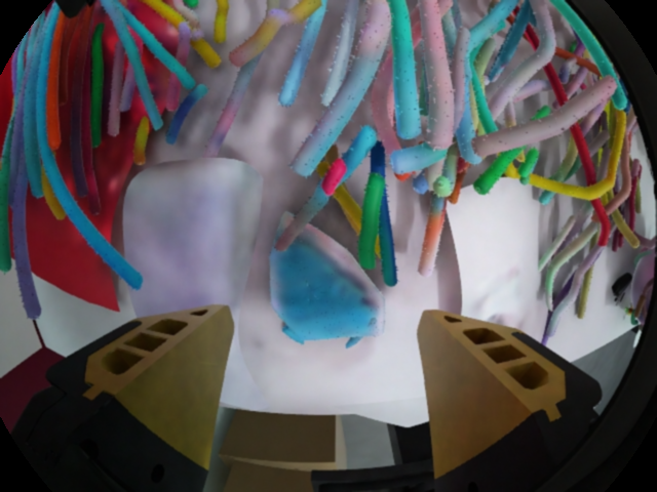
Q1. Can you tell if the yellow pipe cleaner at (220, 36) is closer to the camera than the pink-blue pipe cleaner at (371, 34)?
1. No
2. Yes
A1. 1. No

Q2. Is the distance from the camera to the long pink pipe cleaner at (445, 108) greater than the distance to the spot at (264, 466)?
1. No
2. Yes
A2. 1. No

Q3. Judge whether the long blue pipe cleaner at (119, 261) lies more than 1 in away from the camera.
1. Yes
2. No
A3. 1. Yes

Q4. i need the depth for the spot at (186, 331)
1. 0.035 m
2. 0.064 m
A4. 2. 0.064 m

